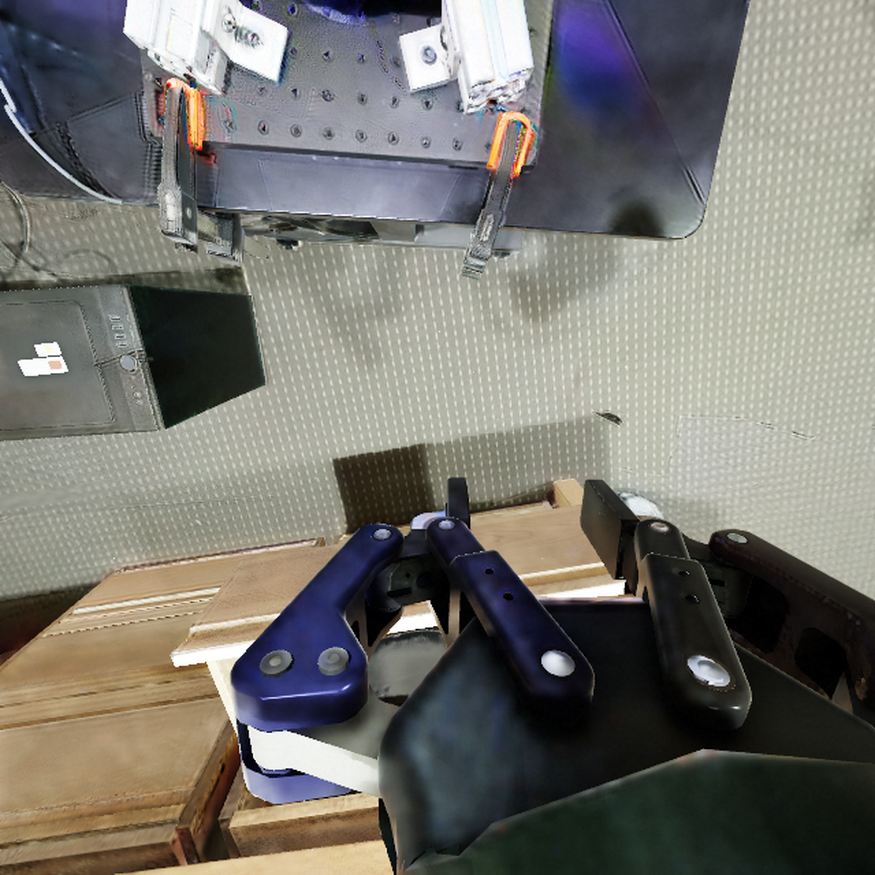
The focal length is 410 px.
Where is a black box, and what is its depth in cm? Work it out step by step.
Pixel: (142, 345)
Opposite edges: (125, 284), (134, 431)
Span in the image = √((134 - 125)² + (431 - 284)²) = 147 px
Physical span ≈ 23.5 cm
Depth = focal length × physical span / span in the image = 410 × 23.5 / 147 = 65.5 cm
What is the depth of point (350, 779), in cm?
7.1
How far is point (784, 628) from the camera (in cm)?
10.1
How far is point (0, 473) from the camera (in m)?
1.189
